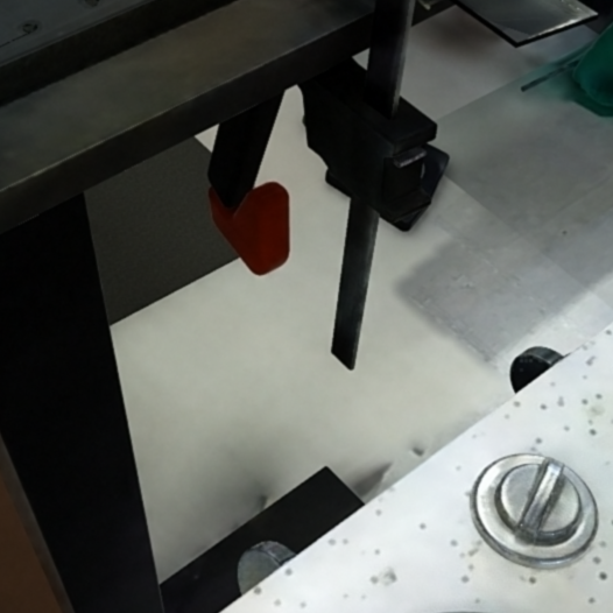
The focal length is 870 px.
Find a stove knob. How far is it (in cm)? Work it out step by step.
Location: (538, 513)
Edge pixels: (519, 465), (555, 539)
Apparent span = √((555 − 519)² + (539 − 465)²) = 82 px
Real span ≈ 3.5 cm
Distance from the camera = focal length × real span ÷ apparent span = 870 × 3.5 ÷ 82 = 37.1 cm
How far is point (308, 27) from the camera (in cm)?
31.9
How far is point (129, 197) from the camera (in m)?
1.27
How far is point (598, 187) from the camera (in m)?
1.32
